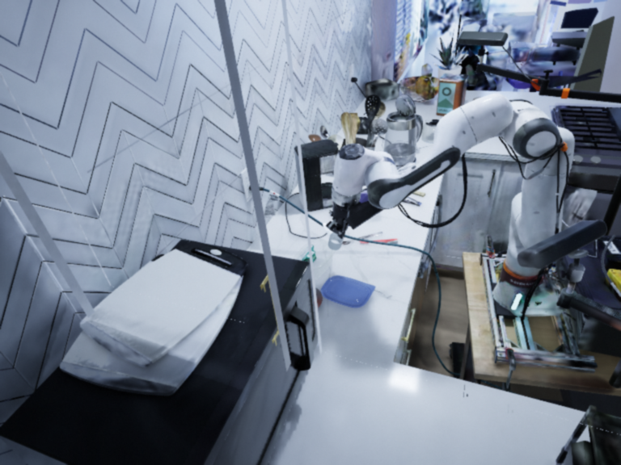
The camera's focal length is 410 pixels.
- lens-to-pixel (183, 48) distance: 1.07 m.
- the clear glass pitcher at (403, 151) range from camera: 1.91 m.
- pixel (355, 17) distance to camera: 2.35 m.
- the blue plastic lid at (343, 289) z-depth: 1.34 m.
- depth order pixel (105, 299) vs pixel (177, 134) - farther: Pixel (177, 134).
